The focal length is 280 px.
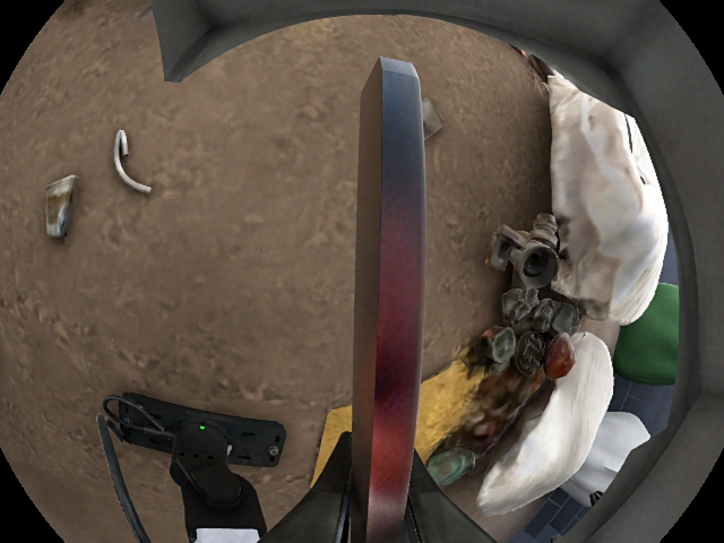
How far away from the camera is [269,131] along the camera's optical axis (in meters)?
0.243

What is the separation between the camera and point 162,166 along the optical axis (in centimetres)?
20.3

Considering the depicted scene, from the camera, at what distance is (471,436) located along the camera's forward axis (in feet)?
1.489

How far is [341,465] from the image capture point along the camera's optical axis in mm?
65

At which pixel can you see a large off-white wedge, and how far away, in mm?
(544, 437), 340 mm

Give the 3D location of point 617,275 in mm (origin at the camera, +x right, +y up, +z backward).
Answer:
(409, -6, -311)

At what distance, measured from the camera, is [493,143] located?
37.8 cm

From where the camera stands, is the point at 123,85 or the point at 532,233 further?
the point at 532,233

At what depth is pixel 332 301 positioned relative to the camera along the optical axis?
30.0 centimetres

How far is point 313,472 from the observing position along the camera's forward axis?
0.325 meters

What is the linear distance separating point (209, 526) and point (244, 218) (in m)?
0.268

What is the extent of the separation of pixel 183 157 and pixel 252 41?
15.1 cm

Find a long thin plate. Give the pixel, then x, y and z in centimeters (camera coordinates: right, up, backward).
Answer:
(399, 322), at (0.6, -0.9, -4.5)

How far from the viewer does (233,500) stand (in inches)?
5.60

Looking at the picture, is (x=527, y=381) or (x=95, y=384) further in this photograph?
(x=527, y=381)

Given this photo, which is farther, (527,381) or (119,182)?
(527,381)

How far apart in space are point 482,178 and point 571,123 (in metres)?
0.166

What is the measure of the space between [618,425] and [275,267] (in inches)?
70.99

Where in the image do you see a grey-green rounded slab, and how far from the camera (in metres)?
[446, 467], 0.396 metres

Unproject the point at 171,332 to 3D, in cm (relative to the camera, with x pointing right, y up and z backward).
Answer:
(-19.1, -6.1, -22.8)
